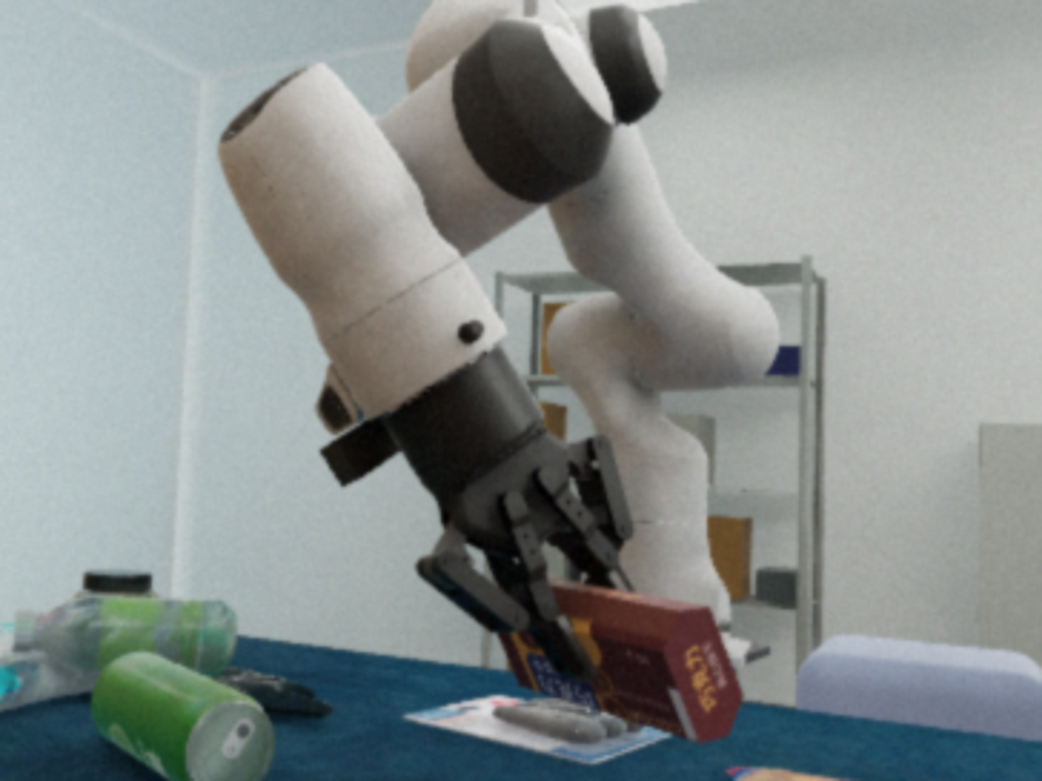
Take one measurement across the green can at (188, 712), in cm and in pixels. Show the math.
True size ≈ 5.4 cm
Endpoints: (159, 772), (206, 678)
Size in the image = √((206 − 159)² + (772 − 678)²) = 105 px
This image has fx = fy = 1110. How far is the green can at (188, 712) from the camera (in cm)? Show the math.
Distance = focal length × true size / size in the image = 1110 × 5.4 / 105 = 57.1 cm
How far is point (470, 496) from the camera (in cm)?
56.6
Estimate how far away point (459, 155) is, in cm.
59.0
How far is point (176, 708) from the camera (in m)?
0.593
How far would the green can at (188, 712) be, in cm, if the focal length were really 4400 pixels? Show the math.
Distance = focal length × true size / size in the image = 4400 × 5.4 / 105 = 226.3 cm
